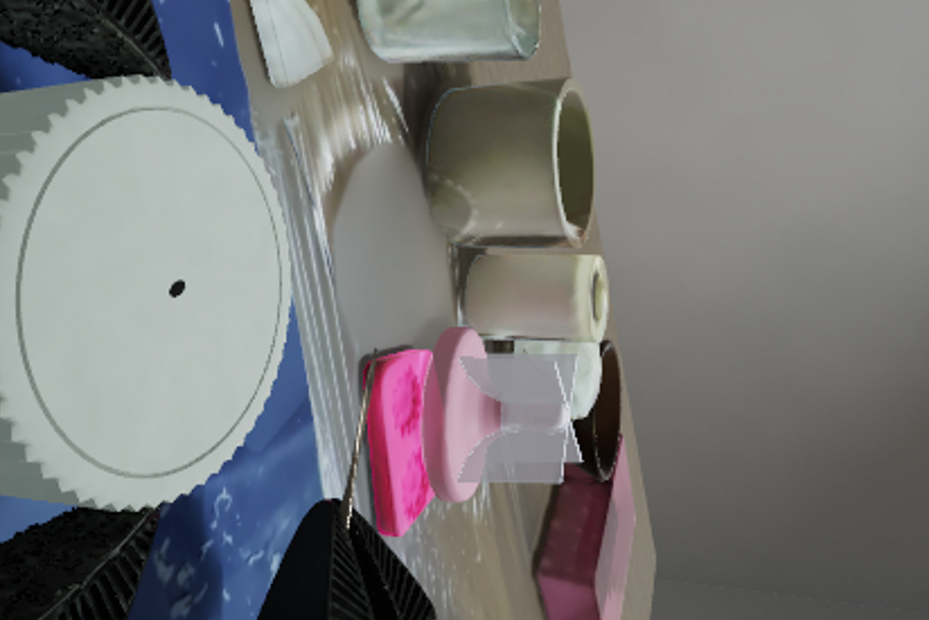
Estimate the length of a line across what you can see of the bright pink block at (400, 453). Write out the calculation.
Actual size ~ 8.6 cm
Edges: (399, 351), (402, 536)
Size in pixels = sqrt((402 - 399)**2 + (536 - 351)**2) = 185 px
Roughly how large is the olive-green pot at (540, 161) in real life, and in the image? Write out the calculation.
Actual size ~ 9.0 cm
Edges: (510, 83), (510, 248)
Size in pixels = 248 - 83 = 165 px
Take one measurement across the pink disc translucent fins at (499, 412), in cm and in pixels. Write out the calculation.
Actual size ~ 7.7 cm
Edges: (422, 416), (570, 409)
Size in pixels = sqrt((570 - 422)**2 + (416 - 409)**2) = 148 px
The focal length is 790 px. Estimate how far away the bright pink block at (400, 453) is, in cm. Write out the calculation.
Depth = focal length * actual size / size in pixels = 790 * 8.6 / 185 = 36.7 cm
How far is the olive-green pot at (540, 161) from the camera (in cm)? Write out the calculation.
Depth = focal length * actual size / size in pixels = 790 * 9.0 / 165 = 43.1 cm
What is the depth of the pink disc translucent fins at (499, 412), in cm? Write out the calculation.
Depth = focal length * actual size / size in pixels = 790 * 7.7 / 148 = 41.1 cm
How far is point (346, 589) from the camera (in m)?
0.22
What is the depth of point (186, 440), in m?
0.17
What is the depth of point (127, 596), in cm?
15.1
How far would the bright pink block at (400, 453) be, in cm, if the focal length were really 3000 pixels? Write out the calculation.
Depth = focal length * actual size / size in pixels = 3000 * 8.6 / 185 = 139.5 cm
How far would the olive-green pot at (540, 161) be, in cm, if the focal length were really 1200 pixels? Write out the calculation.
Depth = focal length * actual size / size in pixels = 1200 * 9.0 / 165 = 65.5 cm
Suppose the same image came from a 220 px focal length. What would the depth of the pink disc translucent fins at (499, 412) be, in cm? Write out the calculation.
Depth = focal length * actual size / size in pixels = 220 * 7.7 / 148 = 11.4 cm
